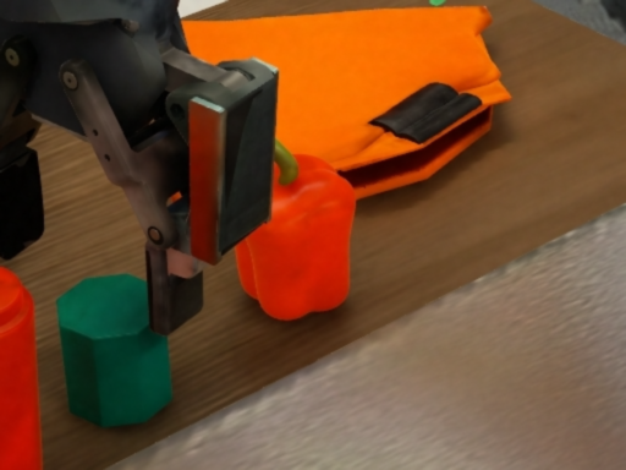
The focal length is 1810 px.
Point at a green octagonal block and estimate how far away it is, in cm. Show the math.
Position in the image: (122, 365)
Endpoints: (106, 275), (124, 424)
Size in the image = sqrt((124 - 106)^2 + (424 - 275)^2) = 150 px
True size: about 5.4 cm
Distance from the camera = focal length * true size / size in the image = 1810 * 5.4 / 150 = 65.2 cm
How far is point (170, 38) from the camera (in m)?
0.56
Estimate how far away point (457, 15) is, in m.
0.86
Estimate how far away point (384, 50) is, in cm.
83.4
